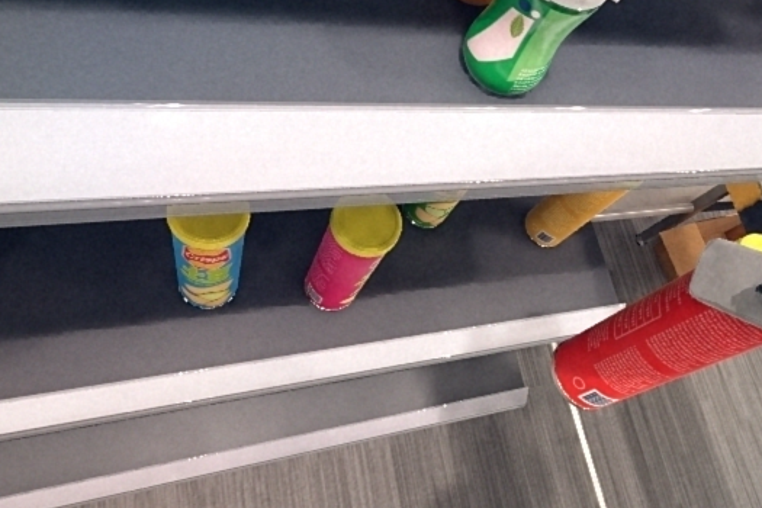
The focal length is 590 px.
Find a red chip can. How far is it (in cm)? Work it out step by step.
Location: (656, 349)
Edge pixels: (642, 297), (674, 380)
Size in pixels = √((674 - 642)² + (380 - 297)²) = 89 px
Actual size ≈ 6.7 cm
Depth = focal length × actual size / size in pixels = 590 × 6.7 / 89 = 44.4 cm
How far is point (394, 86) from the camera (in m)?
0.303
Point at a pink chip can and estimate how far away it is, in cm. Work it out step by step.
Location: (343, 269)
Edge pixels: (313, 260), (361, 285)
Size in pixels = √((361 - 313)² + (285 - 260)²) = 54 px
Actual size ≈ 6.2 cm
Depth = focal length × actual size / size in pixels = 590 × 6.2 / 54 = 67.7 cm
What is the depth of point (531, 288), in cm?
87.4
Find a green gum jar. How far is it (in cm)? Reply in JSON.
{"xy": [514, 44], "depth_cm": 29.0}
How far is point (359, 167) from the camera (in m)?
0.283
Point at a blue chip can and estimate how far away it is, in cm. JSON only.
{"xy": [202, 283], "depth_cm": 62.3}
